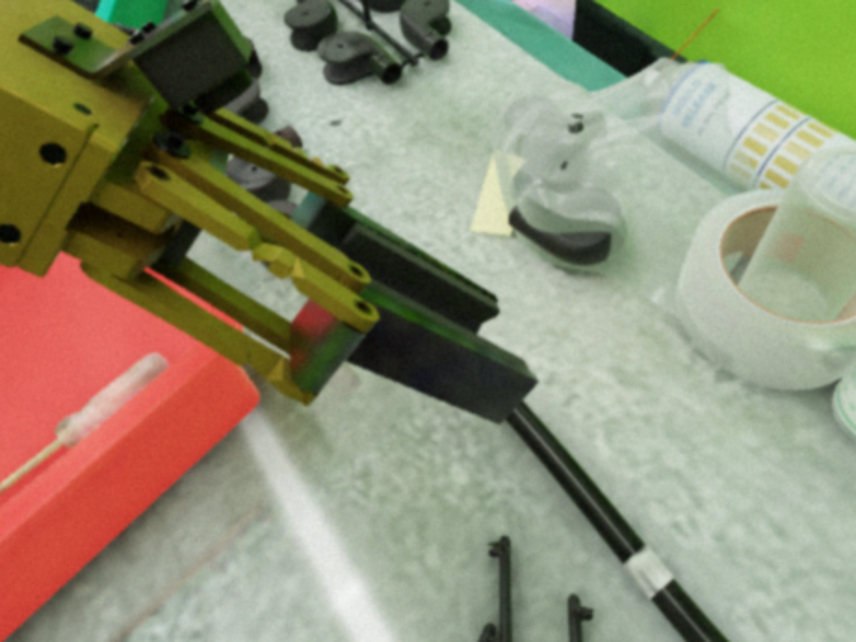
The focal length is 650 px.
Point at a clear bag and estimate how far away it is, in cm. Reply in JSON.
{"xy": [569, 166], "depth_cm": 41.2}
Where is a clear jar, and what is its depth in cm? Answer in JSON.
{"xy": [849, 219], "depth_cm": 29.4}
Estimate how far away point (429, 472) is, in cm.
35.2
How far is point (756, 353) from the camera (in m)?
0.343
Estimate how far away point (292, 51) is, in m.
0.592
